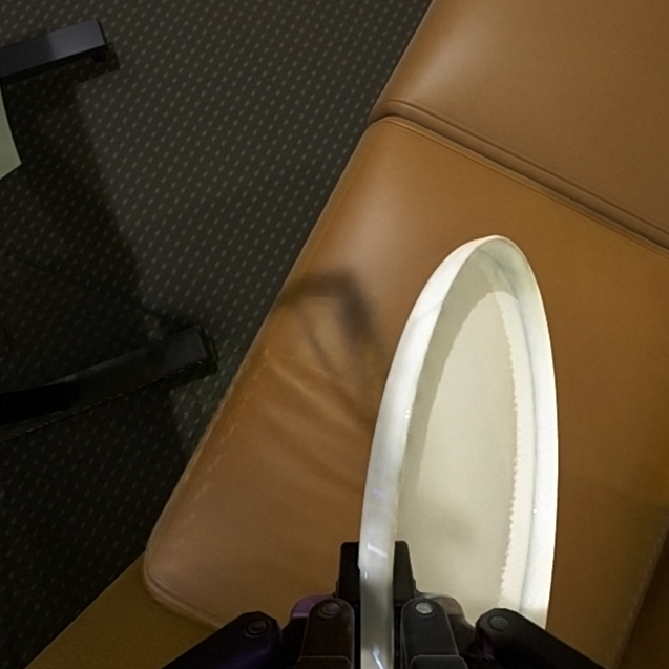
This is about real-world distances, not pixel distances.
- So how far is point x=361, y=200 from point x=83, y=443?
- Approximately 0.819 m.
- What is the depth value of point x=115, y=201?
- Approximately 0.965 m.
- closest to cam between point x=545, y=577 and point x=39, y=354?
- Point x=545, y=577.
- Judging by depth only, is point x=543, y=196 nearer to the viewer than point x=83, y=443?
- Yes.
